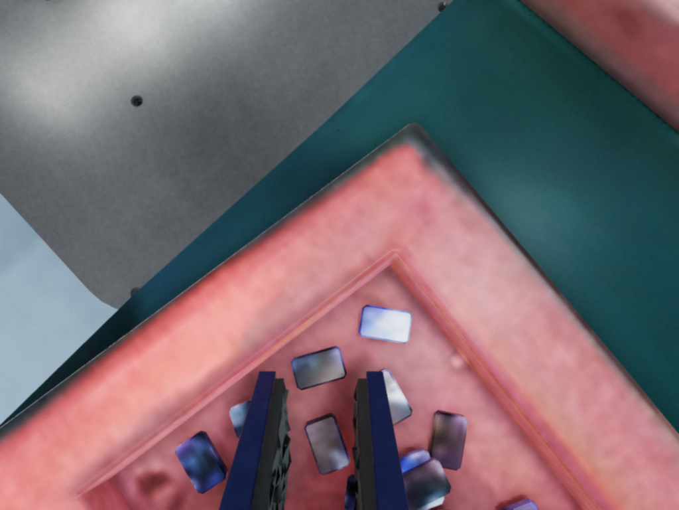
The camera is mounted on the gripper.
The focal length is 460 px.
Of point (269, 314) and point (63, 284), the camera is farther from point (63, 284).
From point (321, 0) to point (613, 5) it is 442 millimeters.
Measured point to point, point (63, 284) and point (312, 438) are 882 millimeters apart.
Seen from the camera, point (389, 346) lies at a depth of 125 millimeters.
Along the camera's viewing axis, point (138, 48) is 505 millimeters out.
